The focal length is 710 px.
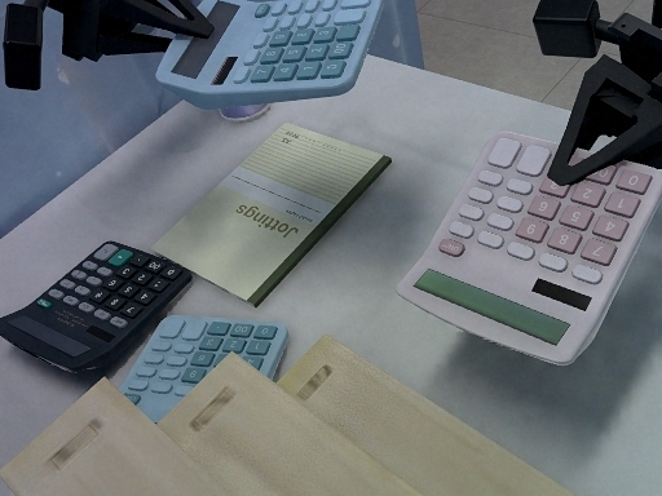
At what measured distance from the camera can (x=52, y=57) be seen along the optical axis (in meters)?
0.77

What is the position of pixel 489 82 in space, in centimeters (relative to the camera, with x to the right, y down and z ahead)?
(44.4, -46.6, 199.9)

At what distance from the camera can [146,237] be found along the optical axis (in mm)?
732

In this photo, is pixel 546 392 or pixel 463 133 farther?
pixel 463 133

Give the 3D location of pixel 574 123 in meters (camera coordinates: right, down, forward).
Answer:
(0.159, -0.081, 0.466)

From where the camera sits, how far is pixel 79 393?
61.3 cm

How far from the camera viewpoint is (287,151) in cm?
76.2

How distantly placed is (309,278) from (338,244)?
45 mm

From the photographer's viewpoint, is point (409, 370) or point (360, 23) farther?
point (409, 370)

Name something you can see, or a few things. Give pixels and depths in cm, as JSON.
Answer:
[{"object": "black calculator", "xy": [132, 292], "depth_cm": 65.2}, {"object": "pale yellow-green notebook", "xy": [261, 206], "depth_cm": 71.3}, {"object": "pink calculator", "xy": [532, 291], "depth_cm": 43.8}]

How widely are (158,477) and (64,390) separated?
0.32 m

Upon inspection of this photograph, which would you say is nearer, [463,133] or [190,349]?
[190,349]

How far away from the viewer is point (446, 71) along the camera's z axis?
2.08 metres

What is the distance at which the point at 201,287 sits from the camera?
66.5 centimetres

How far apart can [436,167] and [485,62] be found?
1477 mm

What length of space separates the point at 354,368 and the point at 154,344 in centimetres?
19.8

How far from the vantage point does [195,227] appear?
28.02 inches

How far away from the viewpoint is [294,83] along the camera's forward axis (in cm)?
48.2
